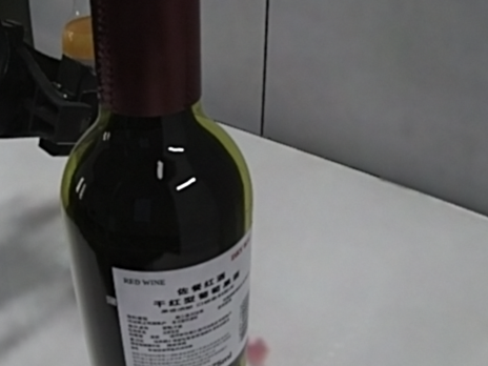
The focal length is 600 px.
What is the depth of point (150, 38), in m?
0.148
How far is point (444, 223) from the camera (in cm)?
41.4
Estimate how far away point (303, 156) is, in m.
0.501
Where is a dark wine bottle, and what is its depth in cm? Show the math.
Position in the image: (145, 303)
Opposite edges: (59, 189), (252, 189)
Size in the image = 252 - 59 = 193 px
Actual size ~ 5.7 cm
Depth = focal length * actual size / size in the image = 600 * 5.7 / 193 = 17.7 cm
